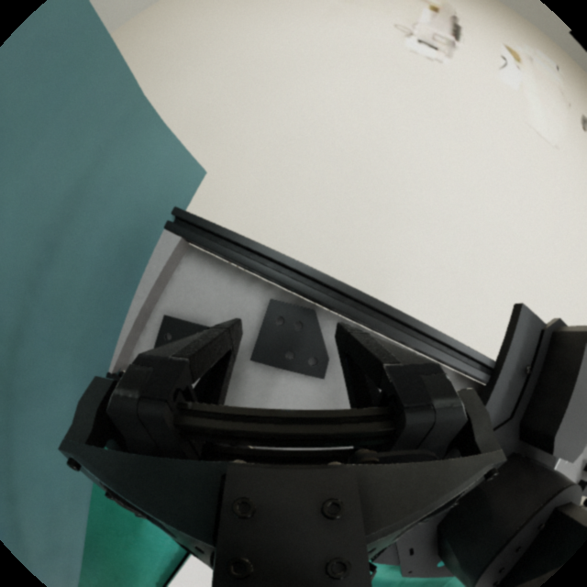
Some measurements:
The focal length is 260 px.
### How far does the camera sit from the point at [252, 104]? Roughly is fine. Don't use digits.
forty-one inches

### I need the actual distance from the point at [344, 476] to the bracket plate seen at [301, 347], not the on-screen one. Roughly is fine. Don't use digits.
six inches

### How far away does the bracket plate seen at [301, 347] sit from the point where this was shot? Roughly is fine. Don't use digits.
eight inches

### Roughly how far is the point at [252, 104] from the point at [361, 284] in the actual scene? Roughly is fine. Don't use digits.
thirty-nine inches

